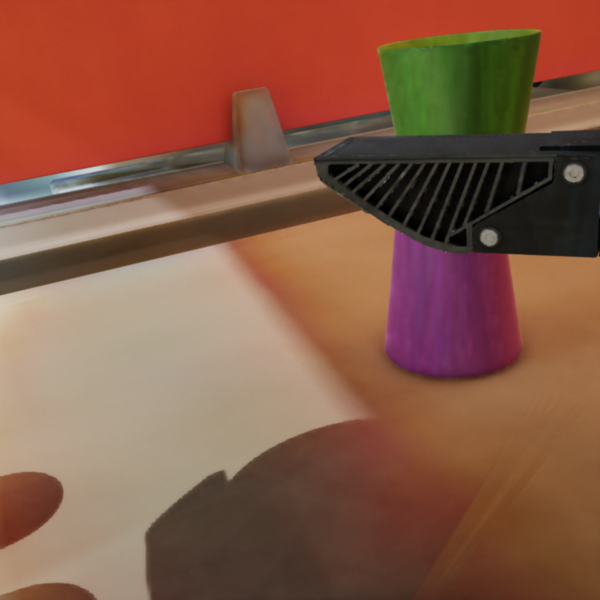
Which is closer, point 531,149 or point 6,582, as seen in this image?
point 531,149

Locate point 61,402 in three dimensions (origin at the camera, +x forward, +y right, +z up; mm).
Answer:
(389, -131, -56)

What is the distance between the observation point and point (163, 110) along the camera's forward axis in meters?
0.62

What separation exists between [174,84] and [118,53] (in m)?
0.05

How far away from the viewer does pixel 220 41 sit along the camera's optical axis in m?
0.62

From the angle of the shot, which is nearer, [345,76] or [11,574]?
[11,574]

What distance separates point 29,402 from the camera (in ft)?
1.29

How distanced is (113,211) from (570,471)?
0.44 m

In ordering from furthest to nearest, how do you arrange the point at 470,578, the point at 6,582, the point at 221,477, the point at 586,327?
the point at 586,327 > the point at 221,477 > the point at 6,582 > the point at 470,578

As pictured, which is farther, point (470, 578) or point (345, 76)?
point (345, 76)

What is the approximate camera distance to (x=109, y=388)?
398 millimetres

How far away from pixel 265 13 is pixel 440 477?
48.0 cm

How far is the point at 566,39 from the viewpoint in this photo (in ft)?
2.54

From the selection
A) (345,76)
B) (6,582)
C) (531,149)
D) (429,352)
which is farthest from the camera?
(345,76)

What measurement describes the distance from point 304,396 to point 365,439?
5.1cm

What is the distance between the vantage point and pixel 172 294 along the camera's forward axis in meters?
0.52

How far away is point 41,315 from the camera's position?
1.681 feet

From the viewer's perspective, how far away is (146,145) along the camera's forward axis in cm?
62.7

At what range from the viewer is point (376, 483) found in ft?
0.97

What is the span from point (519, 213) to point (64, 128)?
51.0 cm

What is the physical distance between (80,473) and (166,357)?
11.3 centimetres

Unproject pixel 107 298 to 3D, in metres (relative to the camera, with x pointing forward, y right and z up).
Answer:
(0.529, -0.144, 0.001)

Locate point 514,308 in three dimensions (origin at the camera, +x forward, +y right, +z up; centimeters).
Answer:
(37.3, 11.3, -0.4)
